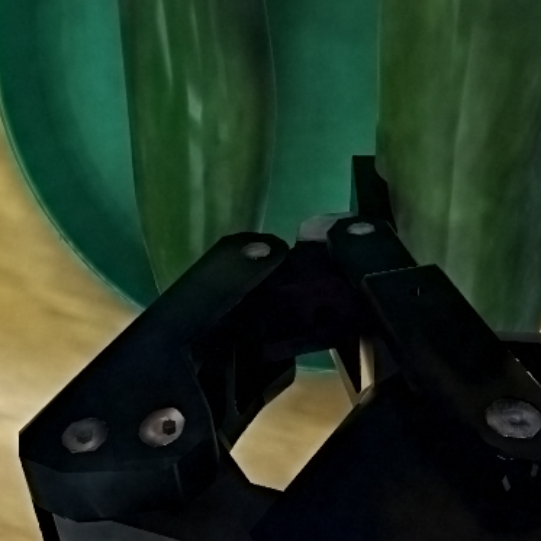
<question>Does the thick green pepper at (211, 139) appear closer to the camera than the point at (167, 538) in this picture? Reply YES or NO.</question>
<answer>NO</answer>
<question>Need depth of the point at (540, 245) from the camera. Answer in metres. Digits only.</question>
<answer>0.15</answer>
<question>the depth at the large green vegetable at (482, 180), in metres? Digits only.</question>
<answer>0.13</answer>
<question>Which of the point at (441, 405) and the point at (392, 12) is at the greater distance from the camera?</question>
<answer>point at (392, 12)</answer>
